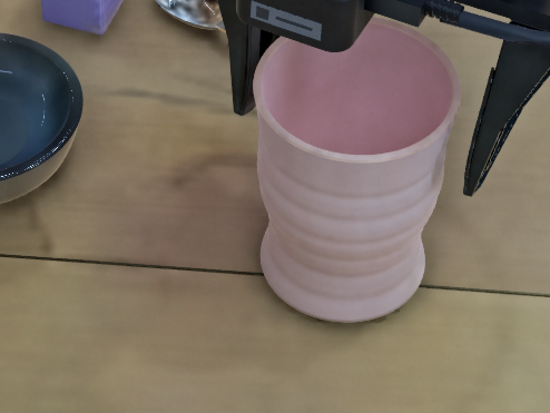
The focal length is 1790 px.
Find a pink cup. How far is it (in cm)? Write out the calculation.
Pixel: (343, 187)
Edges: (258, 174), (444, 166)
Apparent span = sqrt((444 - 258)^2 + (174 - 166)^2) = 186 px
Real span: about 7.0 cm
Distance = focal length * real span / apparent span = 1790 * 7.0 / 186 = 67.4 cm
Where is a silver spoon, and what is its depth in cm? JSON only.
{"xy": [195, 3], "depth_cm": 85.0}
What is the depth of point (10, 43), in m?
0.79
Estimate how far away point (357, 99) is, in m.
0.72
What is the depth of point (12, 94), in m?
0.79
